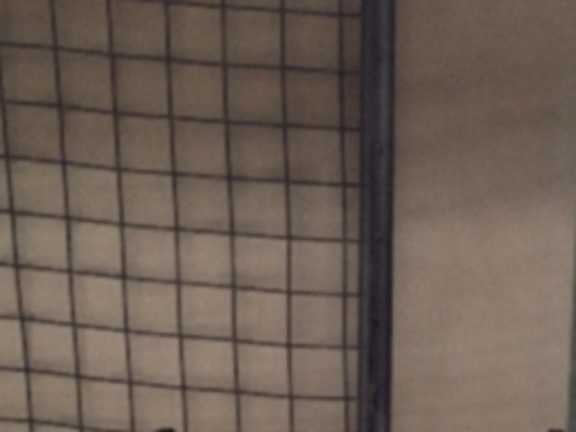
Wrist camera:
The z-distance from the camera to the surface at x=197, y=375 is 26.0 centimeters.
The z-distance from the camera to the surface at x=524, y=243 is 24.6 centimeters.
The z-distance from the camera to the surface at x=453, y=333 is 25.1 centimeters.
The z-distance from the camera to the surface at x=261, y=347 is 25.7 centimeters.
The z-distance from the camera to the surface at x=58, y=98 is 25.0 centimeters.
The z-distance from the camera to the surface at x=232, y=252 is 25.0 centimeters.
